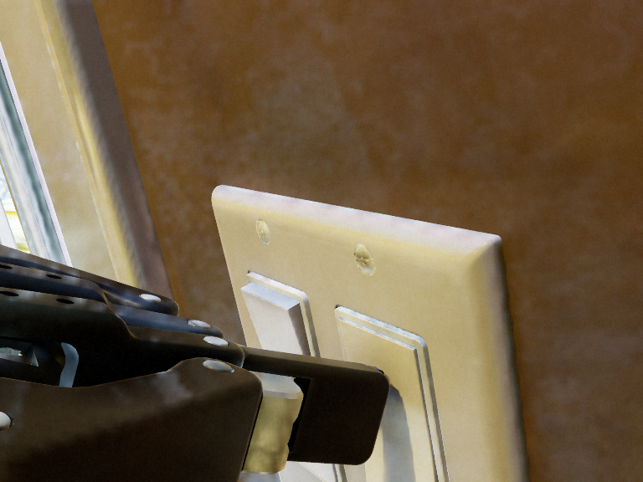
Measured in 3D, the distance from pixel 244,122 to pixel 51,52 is 125 mm.
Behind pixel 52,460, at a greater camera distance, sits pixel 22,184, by 499 mm.
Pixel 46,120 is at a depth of 394 mm.
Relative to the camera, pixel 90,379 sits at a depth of 116 mm.
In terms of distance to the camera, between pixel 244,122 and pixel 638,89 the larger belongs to pixel 244,122.
